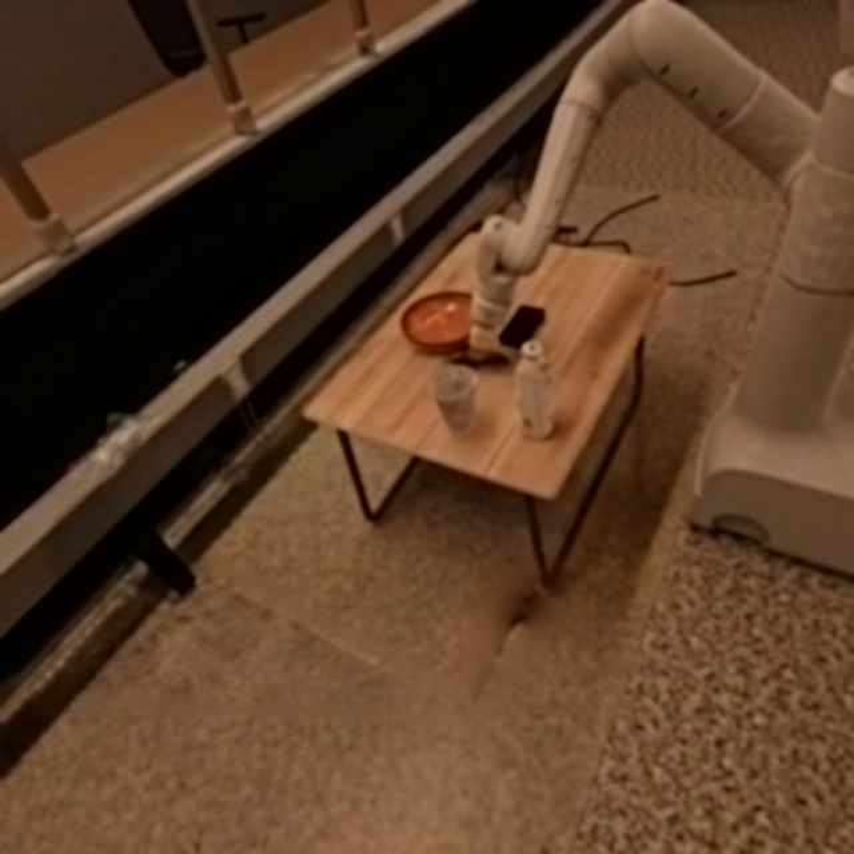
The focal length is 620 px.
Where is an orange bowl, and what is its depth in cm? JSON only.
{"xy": [422, 318], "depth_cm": 155.2}
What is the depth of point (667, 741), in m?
1.234
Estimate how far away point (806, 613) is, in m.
1.361
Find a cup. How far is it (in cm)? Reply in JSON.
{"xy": [455, 402], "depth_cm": 118.4}
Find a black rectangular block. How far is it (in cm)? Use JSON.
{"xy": [519, 323], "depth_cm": 145.3}
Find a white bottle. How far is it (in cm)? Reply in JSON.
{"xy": [538, 408], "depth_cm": 116.0}
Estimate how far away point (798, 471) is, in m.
1.283
